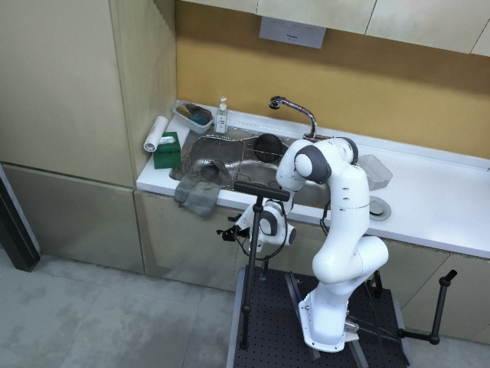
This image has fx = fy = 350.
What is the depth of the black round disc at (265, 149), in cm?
203.5
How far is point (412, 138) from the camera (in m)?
1.916
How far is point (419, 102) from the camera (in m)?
1.772
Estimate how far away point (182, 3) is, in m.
1.628
